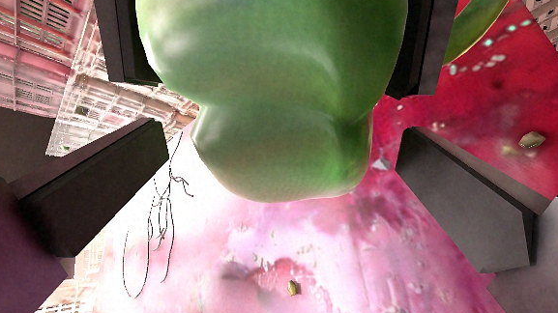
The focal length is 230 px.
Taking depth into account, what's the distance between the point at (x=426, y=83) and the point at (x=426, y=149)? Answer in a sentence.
The Euclidean distance from the point at (x=426, y=83) to the point at (x=426, y=149) measures 18 millimetres.
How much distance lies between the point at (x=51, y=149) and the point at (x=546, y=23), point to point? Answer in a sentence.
A straight line from the point at (x=51, y=149) to the point at (x=546, y=23) would be 1660 millimetres long.
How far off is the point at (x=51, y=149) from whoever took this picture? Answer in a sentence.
Along the camera's viewing axis, the point at (x=51, y=149) is 1042 millimetres out.
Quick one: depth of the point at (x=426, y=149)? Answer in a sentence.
The photo places the point at (x=426, y=149) at a depth of 62 millimetres.
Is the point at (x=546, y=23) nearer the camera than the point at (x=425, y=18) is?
No
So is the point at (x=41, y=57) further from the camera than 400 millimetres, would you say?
Yes
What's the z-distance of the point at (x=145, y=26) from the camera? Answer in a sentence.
The photo places the point at (x=145, y=26) at a depth of 46 millimetres.
